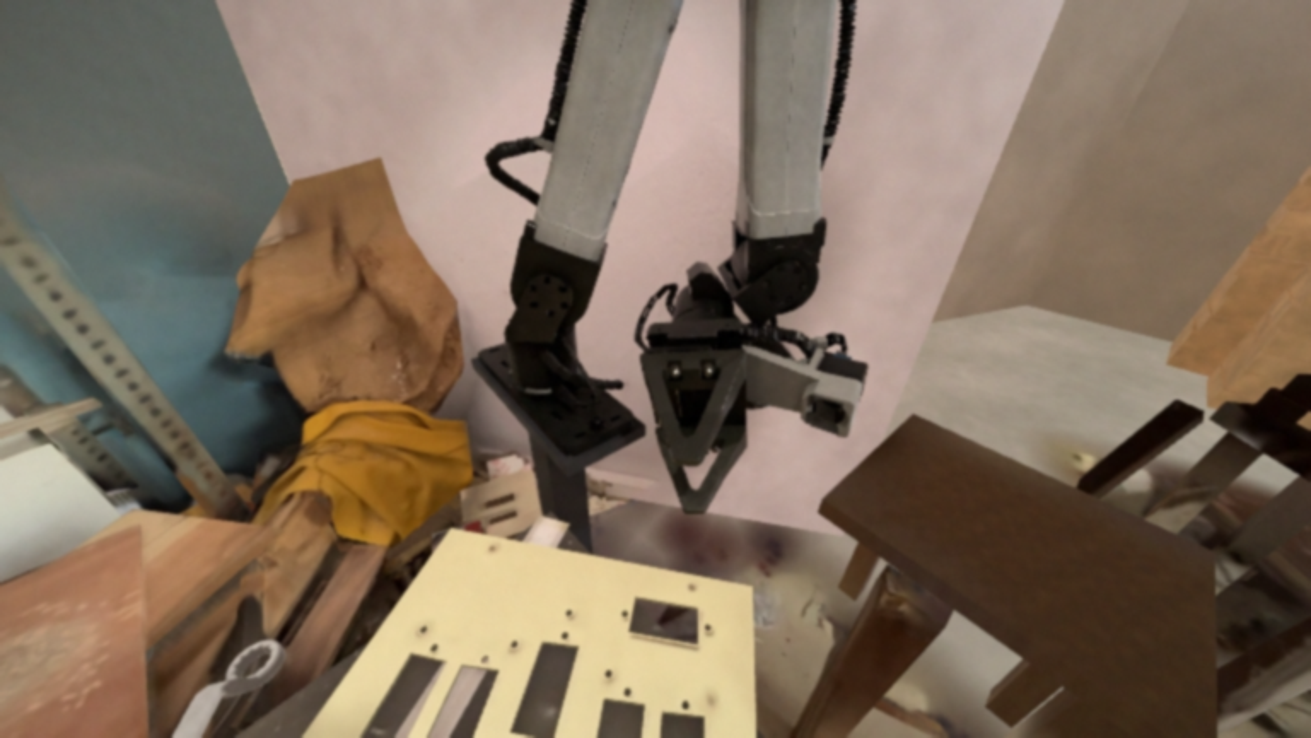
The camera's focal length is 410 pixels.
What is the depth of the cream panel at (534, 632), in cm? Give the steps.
Real span ≈ 21.0 cm
Edges: (375, 632), (754, 632)
Span in the image = 754 − 375 = 379 px
Distance = focal length × real span / span in the image = 410 × 21.0 / 379 = 22.7 cm
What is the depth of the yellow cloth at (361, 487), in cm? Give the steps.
Real span ≈ 20.1 cm
Edges: (353, 539), (377, 401)
Span in the image = √((377 − 353)² + (539 − 401)²) = 140 px
Distance = focal length × real span / span in the image = 410 × 20.1 / 140 = 58.9 cm
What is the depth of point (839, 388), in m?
0.255
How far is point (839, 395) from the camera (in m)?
0.250
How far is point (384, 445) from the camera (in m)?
0.624
